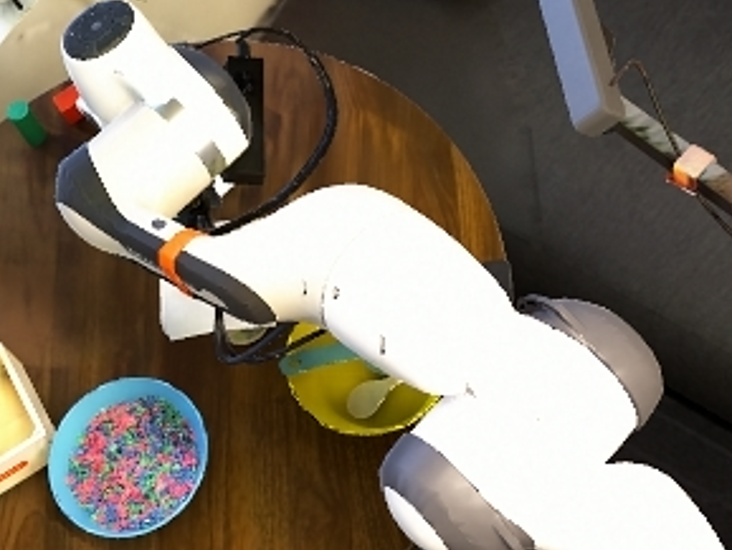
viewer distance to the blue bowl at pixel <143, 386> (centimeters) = 150
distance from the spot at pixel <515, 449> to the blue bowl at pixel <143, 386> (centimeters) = 62
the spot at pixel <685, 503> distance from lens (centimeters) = 98
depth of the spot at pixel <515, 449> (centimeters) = 98
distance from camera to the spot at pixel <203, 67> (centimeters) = 119
